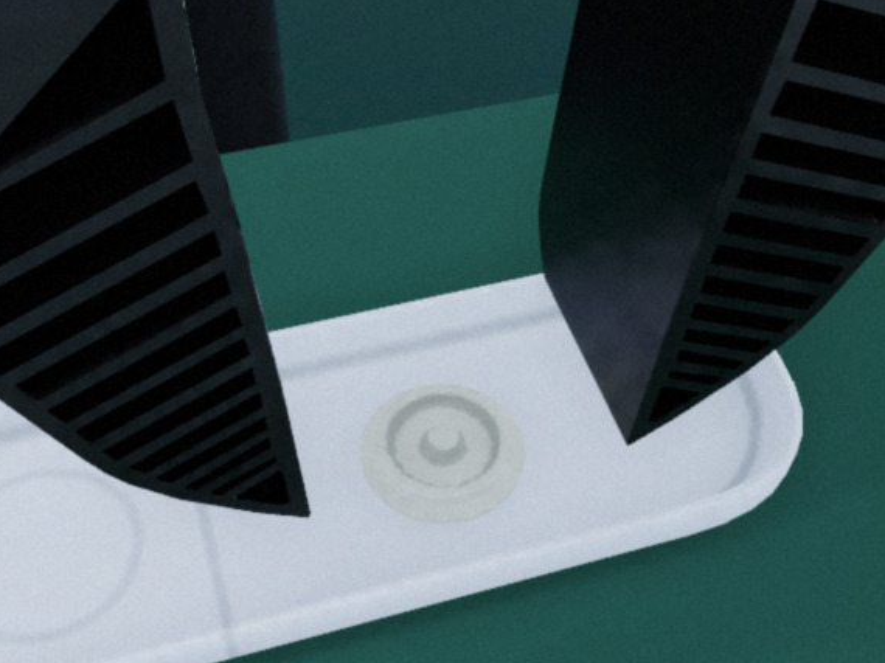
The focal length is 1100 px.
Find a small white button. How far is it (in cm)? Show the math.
Location: (460, 454)
Edges: (362, 441), (523, 466)
Apparent size = √((523 − 362)² + (466 − 441)²) = 163 px
Actual size ≈ 1.8 cm
Distance from the camera = focal length × actual size ÷ apparent size = 1100 × 1.8 ÷ 163 = 12.1 cm
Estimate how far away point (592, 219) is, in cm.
10.1
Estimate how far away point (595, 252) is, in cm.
10.2
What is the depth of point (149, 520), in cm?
11.8
